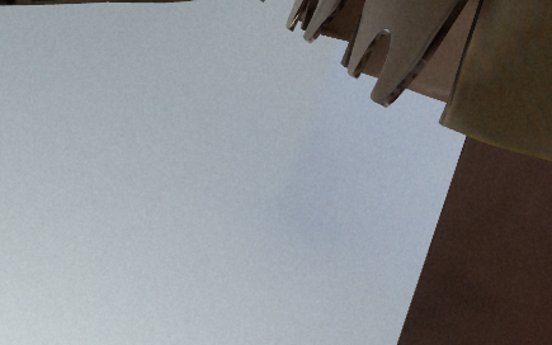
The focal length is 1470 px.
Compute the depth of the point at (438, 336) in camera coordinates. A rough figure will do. 97 centimetres.
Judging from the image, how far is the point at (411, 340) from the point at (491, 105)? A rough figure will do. 53 centimetres.
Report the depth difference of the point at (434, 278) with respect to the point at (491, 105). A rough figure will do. 50 centimetres.
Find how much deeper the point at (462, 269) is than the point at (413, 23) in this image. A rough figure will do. 46 centimetres.
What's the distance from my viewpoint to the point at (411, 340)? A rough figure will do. 99 centimetres.
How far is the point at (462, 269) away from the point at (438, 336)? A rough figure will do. 5 centimetres.
